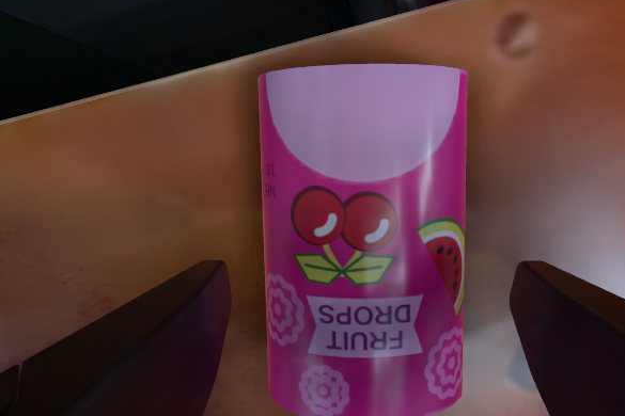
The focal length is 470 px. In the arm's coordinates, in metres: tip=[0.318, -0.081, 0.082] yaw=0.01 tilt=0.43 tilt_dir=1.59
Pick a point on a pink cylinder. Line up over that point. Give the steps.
Pink cylinder: at (393, 197)
Spot straight below the gripper: (364, 244)
Offset right in the picture ≈ 0.004 m
Offset up in the picture ≈ 0.014 m
Picture right, in the arm's axes = (cos(yaw), sin(yaw)) = (cos(0.01), sin(0.01)) = (1.000, 0.010)
Picture up, in the arm's axes = (-sin(yaw), cos(yaw)) = (-0.010, 1.000)
Move = offset right × picture right + offset up × picture up = 0.004 × (1.000, 0.010) + 0.014 × (-0.010, 1.000) = (0.004, 0.014) m
Target = tip + move = (0.318, -0.081) + (0.004, 0.014) = (0.322, -0.067) m
Distance to move = √(0.004² + 0.014²) = 0.015 m
Lined up to begin with (within 0.02 m)? 0.015 < 0.02, so yes
